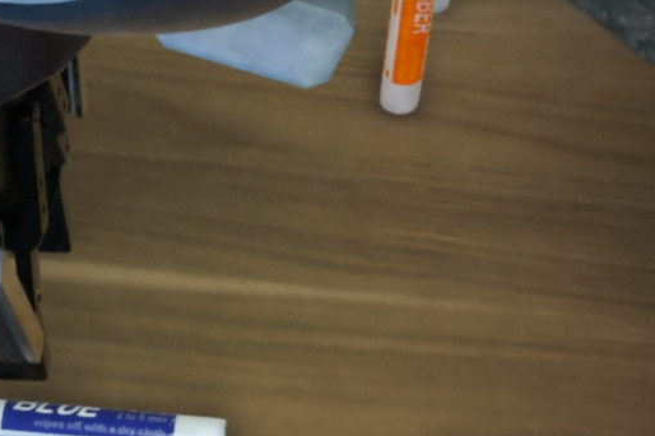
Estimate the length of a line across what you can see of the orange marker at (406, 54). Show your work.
True span ≈ 1.7 cm
Endpoints: (385, 52), (425, 57)
Span in the image = √((425 − 385)² + (57 − 52)²) = 40 px
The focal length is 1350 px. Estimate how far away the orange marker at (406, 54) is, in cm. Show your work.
Depth = focal length × true span / span in the image = 1350 × 1.7 / 40 = 57.4 cm
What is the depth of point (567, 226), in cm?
56.1
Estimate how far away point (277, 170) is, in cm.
58.6
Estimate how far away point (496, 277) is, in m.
0.544
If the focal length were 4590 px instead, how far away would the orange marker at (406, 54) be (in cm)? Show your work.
Depth = focal length × true span / span in the image = 4590 × 1.7 / 40 = 195.1 cm
